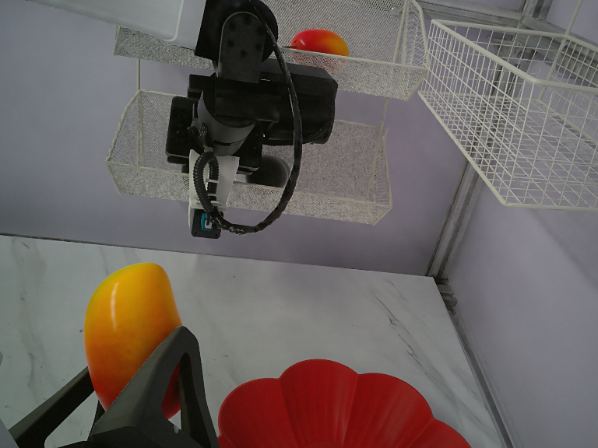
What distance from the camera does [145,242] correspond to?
84.2 centimetres

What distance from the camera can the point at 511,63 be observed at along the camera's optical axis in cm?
66.8

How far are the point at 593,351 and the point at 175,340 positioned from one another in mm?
415

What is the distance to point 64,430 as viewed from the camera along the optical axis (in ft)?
1.672

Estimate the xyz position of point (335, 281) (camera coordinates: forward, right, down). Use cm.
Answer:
(77.3, 5.5, 8.6)

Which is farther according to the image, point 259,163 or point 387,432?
point 259,163

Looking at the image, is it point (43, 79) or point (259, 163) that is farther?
point (43, 79)

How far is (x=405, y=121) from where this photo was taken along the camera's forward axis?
73.9 centimetres

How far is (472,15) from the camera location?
25.70 inches

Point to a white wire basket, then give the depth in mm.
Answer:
(563, 85), 308 mm

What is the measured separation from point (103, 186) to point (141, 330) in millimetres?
586

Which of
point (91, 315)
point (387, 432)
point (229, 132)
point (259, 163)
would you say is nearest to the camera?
point (91, 315)

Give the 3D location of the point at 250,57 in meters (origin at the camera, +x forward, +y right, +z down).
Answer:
(0.444, -0.040, -0.139)

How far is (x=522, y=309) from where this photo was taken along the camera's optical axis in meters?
0.619

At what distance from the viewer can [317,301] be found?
0.728 metres

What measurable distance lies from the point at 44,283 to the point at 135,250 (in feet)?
0.415

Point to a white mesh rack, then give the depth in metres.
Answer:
(394, 9), 0.628 metres

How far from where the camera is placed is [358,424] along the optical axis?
1.781ft

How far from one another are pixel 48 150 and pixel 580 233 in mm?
694
